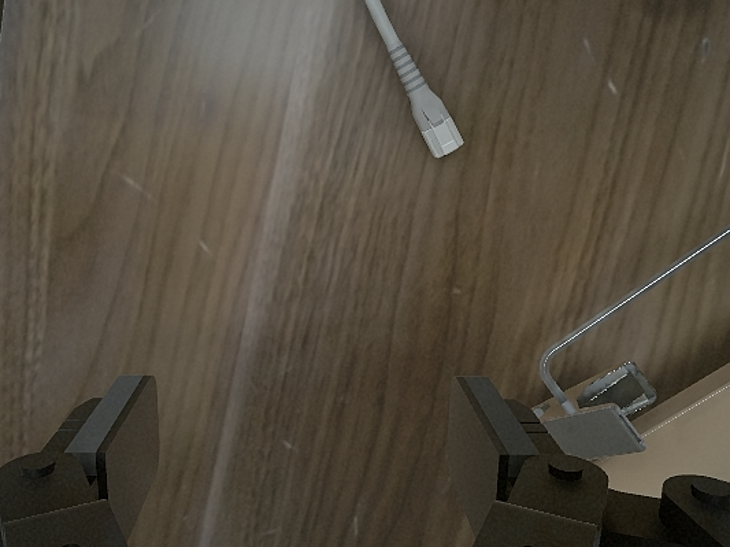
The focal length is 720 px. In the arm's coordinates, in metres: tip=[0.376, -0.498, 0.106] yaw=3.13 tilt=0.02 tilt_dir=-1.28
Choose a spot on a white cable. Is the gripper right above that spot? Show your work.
White cable: at (447, 135)
Where the gripper would land: (307, 279)
Gap right in the image ≈ 0.050 m
Gap up in the image ≈ 0.056 m
Image right, in the arm's axes = (cos(yaw), sin(yaw)) = (cos(3.13), sin(3.13)) = (-1.000, 0.012)
Image up, in the arm's axes = (-sin(yaw), cos(yaw)) = (-0.012, -1.000)
Move = gap right * image right + gap up * image up = 0.050 * (-1.000, 0.012) + 0.056 * (-0.012, -1.000) = (-0.051, -0.055) m
Target = tip + move = (0.376, -0.498) + (-0.051, -0.055) = (0.325, -0.553) m
Distance to move = sqrt((-0.051)^2 + (-0.055)^2) = 0.075 m
Lined up (within 0.02 m)? 0.075 >= 0.02, so no
